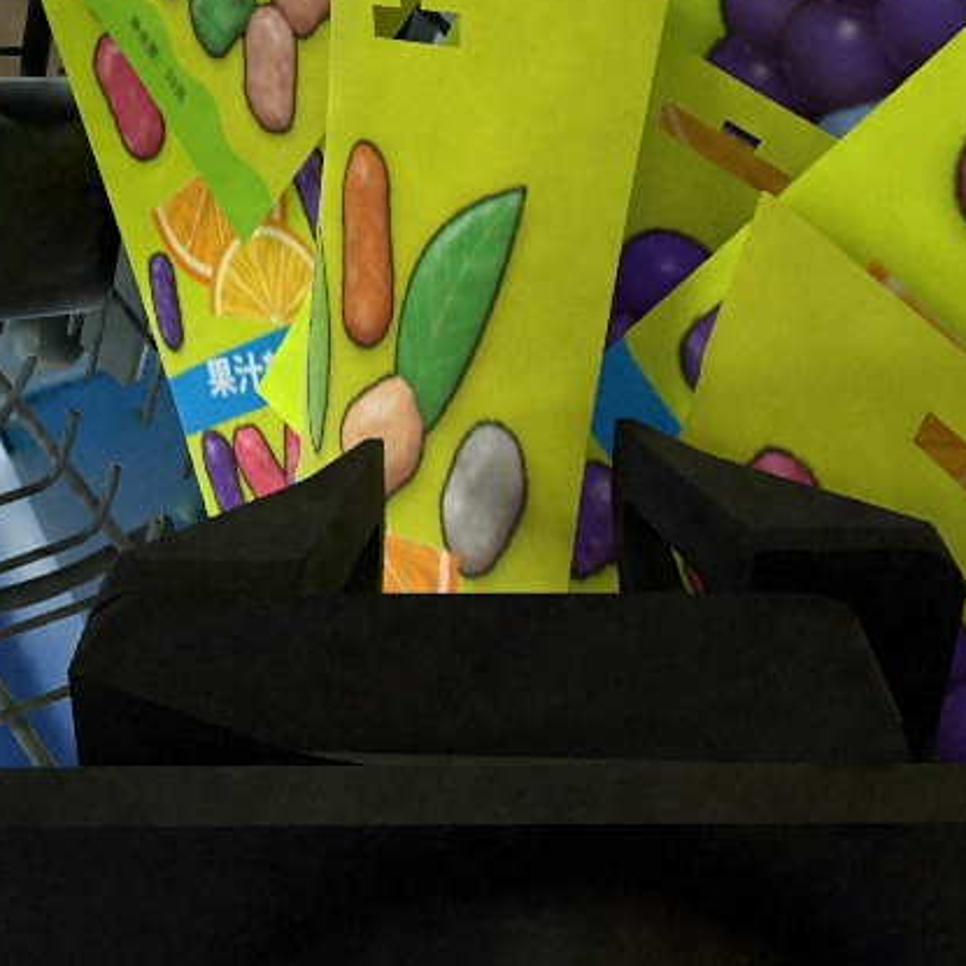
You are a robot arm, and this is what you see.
Q1. If the end effector should aim straight at the point at (x=212, y=473), what in-plane move is needed, in millimeters?
A1. Left by 70mm and down by 76mm.

Q2. Operator question: how far should I jog the arm left/right and up/down to center on the point at (x=147, y=80), in millimeters?
A2. Left by 79mm and up by 24mm.

Q3. On which side, left or right, of the fingers is the grey wire shopping cart at (x=64, y=341)?
A3. Left.

Q4. Compute the lateral displacement of the point at (x=199, y=301) from the center of the fingertips. Answer in millimeters.
A4. Left by 70mm.

Q5. After a 80mm push forward along its pointing axis, is the end effector still shy of the point at (x=199, y=301)? Write 1 for yes and 0 for no.
A5. 1

